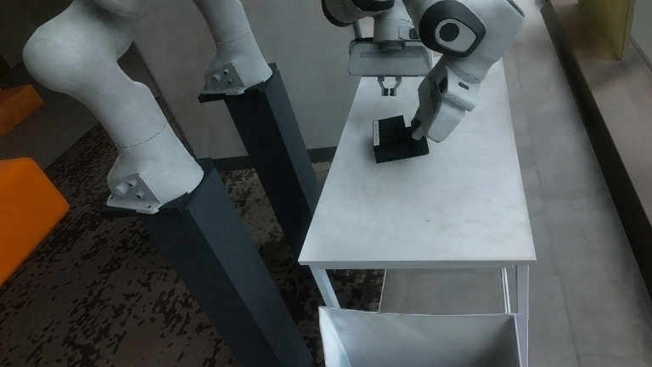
Q: What margin of depth does the spot at <295, 219> have over the black container near <385, 149>?
A: 0.65m, approximately.
Q: Guess how far the spot at <598, 70> is from the lens.
A: The depth is 2.29m.
Q: Looking at this photo, what's the depth of the spot at <389, 127>?
A: It's 1.01m away.
Q: How much distance separates the camera from the spot at <299, 91>?
A: 1.97m from the camera.
Q: Quick one: depth of the spot at <542, 342>?
A: Its depth is about 1.35m.
Q: Say how far the black container near <385, 149> is from the spot at <299, 91>.
A: Just about 1.09m.
